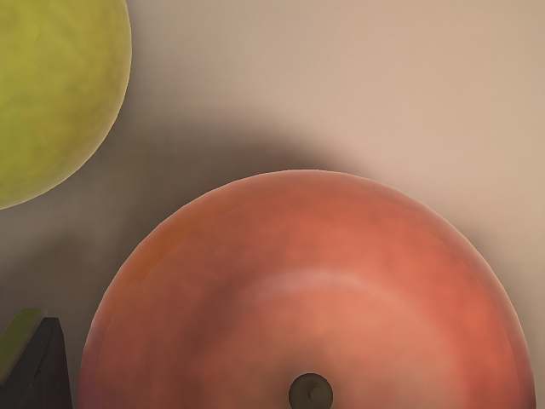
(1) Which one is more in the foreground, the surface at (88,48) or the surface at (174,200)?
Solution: surface at (88,48)
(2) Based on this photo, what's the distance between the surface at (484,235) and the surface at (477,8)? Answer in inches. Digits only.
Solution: 2.2
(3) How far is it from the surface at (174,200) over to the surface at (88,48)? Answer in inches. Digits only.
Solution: 1.9
